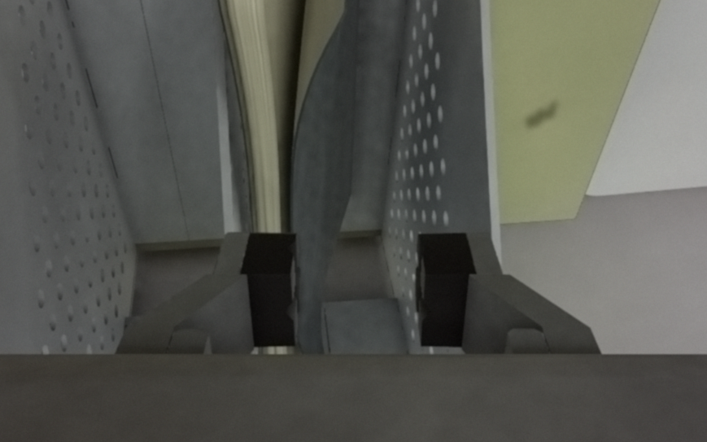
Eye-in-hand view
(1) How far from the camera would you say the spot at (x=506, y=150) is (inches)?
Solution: That's 17.0in.
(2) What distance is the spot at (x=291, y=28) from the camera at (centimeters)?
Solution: Its depth is about 21.8cm.
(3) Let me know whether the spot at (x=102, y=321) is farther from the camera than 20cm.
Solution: Yes
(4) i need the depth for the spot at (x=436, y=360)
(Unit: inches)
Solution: Looks like 3.8in.
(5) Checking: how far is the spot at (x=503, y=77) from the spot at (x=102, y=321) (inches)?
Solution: Best guess: 9.9in.
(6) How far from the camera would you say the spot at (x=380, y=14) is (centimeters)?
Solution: Estimated at 34.7cm.
